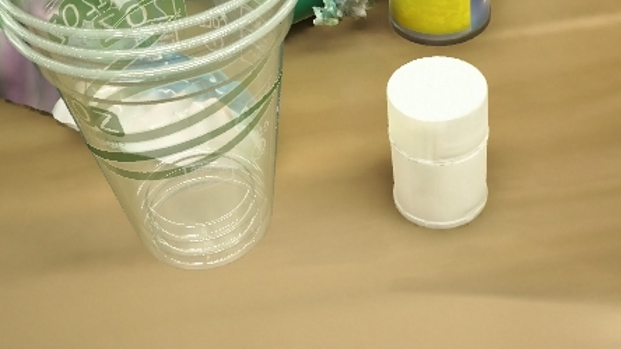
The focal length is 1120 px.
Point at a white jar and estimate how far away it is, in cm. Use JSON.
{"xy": [445, 109], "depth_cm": 37.4}
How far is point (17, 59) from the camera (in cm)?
46.9
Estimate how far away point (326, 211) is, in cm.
41.4
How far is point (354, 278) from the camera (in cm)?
38.7
